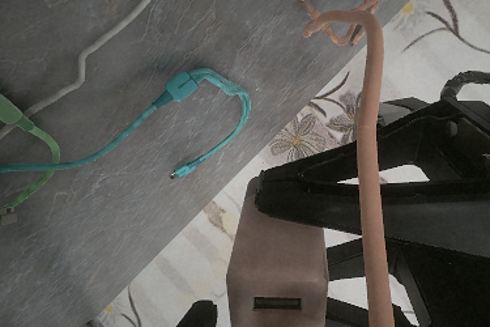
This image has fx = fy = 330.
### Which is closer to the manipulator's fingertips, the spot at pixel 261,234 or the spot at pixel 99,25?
The spot at pixel 261,234 — that one's closer.

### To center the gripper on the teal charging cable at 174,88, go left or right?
Left, as far as I can tell.

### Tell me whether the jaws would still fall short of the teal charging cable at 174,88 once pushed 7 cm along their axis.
yep

